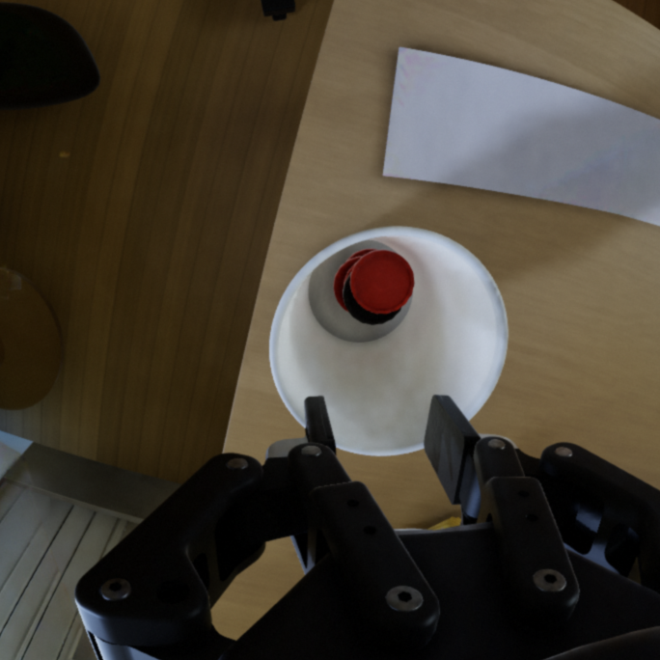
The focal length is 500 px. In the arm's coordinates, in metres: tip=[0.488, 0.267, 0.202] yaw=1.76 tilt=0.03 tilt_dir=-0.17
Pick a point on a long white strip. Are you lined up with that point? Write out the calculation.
Long white strip: pixel (533, 131)
Spot straight below the gripper: (342, 323)
Gap right in the picture ≈ 0.114 m
Gap up in the picture ≈ 0.118 m
Picture right, in the arm's axes = (cos(yaw), sin(yaw)) = (cos(1.76), sin(1.76)) = (-0.188, 0.982)
Picture up, in the arm's axes = (-sin(yaw), cos(yaw)) = (-0.982, -0.188)
Move = gap right × picture right + gap up × picture up = 0.114 × (-0.188, 0.982) + 0.118 × (-0.982, -0.188) = (-0.137, 0.090) m
Goal = tip + move = (0.488, 0.267) + (-0.137, 0.090) = (0.351, 0.357) m
Length of the move = √((-0.137)² + 0.090²) = 0.164 m
Lined up (within 0.02 m)? 0.164 ≥ 0.02, so no
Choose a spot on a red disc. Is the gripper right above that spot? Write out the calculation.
Red disc: pixel (372, 285)
Spot straight below the gripper: (342, 323)
Gap right in the picture ≈ 0.012 m
Gap up in the picture ≈ 0.029 m
Picture right, in the arm's axes = (cos(yaw), sin(yaw)) = (cos(1.76), sin(1.76)) = (-0.188, 0.982)
Picture up, in the arm's axes = (-sin(yaw), cos(yaw)) = (-0.982, -0.188)
Move = gap right × picture right + gap up × picture up = 0.012 × (-0.188, 0.982) + 0.029 × (-0.982, -0.188) = (-0.031, 0.006) m
Goal = tip + move = (0.488, 0.267) + (-0.031, 0.006) = (0.457, 0.273) m
Length of the move = √((-0.031)² + 0.006²) = 0.032 m
Lined up (within 0.02 m)? 0.032 ≥ 0.02, so no
